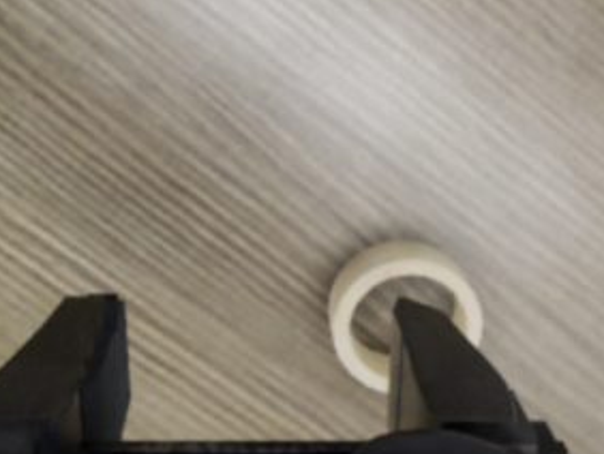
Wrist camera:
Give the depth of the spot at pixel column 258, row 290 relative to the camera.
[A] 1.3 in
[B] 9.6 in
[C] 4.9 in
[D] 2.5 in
B
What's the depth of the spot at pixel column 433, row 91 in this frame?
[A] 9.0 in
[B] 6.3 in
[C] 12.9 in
A
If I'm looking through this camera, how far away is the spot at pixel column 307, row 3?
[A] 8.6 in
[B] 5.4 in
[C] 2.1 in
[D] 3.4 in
A
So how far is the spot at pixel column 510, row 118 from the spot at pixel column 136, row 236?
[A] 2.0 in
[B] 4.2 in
B
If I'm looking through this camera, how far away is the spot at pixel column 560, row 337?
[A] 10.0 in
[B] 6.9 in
A
